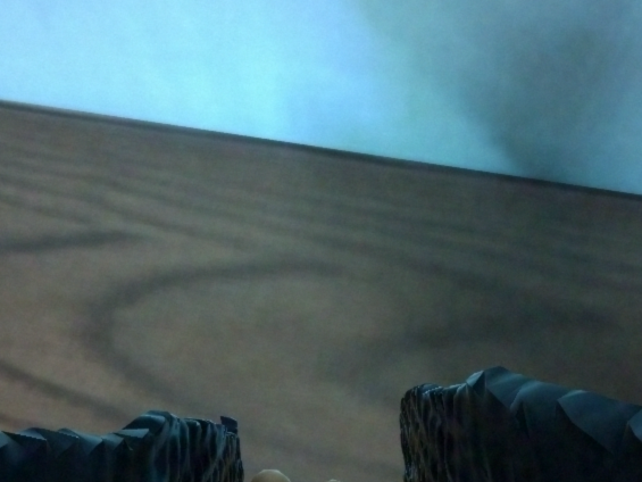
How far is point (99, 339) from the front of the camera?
213 mm

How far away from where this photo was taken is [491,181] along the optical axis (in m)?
0.250

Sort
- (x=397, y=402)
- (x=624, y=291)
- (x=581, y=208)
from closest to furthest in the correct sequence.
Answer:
(x=397, y=402) < (x=624, y=291) < (x=581, y=208)

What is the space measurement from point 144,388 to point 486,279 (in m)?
0.145

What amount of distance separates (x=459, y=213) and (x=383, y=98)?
6.1cm

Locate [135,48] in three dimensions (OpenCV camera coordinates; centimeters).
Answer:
(-8.0, -8.2, 23.5)

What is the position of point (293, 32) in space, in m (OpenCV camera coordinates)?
(-0.010, -0.080, 0.210)

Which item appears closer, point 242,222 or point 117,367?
point 117,367

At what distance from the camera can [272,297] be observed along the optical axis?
22.1cm

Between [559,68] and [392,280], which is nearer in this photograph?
[559,68]

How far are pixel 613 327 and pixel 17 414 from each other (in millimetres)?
233

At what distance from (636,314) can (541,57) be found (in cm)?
10.9

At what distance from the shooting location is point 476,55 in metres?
0.201

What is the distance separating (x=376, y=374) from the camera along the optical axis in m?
0.202

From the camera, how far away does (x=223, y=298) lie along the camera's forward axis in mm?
221

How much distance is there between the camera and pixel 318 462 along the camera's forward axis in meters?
0.186

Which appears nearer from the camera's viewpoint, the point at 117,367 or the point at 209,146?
the point at 117,367

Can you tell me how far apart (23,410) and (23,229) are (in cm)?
8.4

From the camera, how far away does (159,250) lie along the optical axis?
0.767 feet

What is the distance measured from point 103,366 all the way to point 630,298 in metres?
0.214

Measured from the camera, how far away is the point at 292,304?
0.219 meters

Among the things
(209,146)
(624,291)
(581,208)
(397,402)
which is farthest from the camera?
(209,146)

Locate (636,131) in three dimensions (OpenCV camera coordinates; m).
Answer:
(0.127, -0.044, 0.214)
